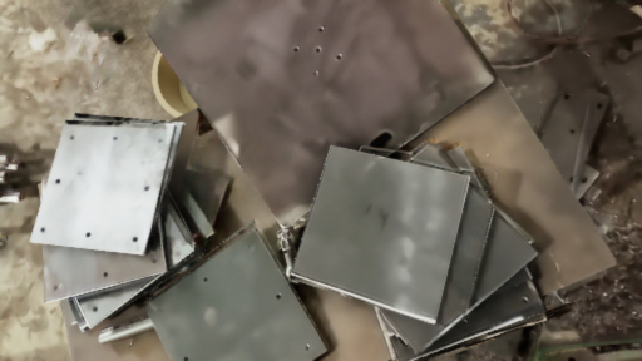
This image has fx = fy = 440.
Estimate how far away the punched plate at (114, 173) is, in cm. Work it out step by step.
Actual size ≈ 12.4 cm
Edge pixels: (88, 249), (117, 121)
Apparent size = √((117 − 88)² + (249 − 121)²) = 131 px
Distance from the camera = focal length × actual size / apparent size = 440 × 12.4 / 131 = 41.6 cm
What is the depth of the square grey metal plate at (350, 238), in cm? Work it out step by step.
Actual size ≈ 12.4 cm
Edge pixels: (308, 214), (452, 250)
Apparent size = √((452 − 308)² + (250 − 214)²) = 148 px
Distance from the camera = focal length × actual size / apparent size = 440 × 12.4 / 148 = 36.9 cm
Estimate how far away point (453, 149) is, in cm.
38.7
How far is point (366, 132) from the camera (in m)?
0.40
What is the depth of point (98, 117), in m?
0.44
